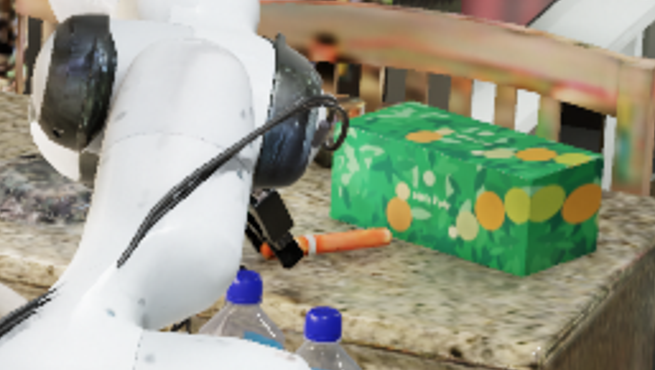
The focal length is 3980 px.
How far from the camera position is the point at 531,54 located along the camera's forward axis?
403.4 centimetres

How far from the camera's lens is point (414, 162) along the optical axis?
11.927 feet

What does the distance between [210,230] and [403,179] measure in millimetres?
896

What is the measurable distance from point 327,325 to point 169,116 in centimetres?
49.0

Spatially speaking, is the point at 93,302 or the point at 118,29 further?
the point at 118,29

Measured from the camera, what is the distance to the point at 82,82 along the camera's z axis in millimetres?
2909

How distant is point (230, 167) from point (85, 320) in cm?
16.9

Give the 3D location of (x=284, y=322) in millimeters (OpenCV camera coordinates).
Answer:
(-38, 120, 3476)

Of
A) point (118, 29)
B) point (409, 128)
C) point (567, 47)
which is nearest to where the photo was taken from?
point (118, 29)

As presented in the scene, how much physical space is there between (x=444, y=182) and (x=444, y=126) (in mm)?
95

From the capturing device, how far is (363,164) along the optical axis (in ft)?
12.054

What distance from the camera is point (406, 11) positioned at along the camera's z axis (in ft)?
13.367

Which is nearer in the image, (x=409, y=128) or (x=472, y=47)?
(x=409, y=128)

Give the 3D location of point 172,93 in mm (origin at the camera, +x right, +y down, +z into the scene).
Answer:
(-110, -65, 2816)

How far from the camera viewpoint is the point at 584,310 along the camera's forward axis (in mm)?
3523

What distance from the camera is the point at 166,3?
3.000 metres

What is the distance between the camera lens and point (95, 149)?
2953 millimetres
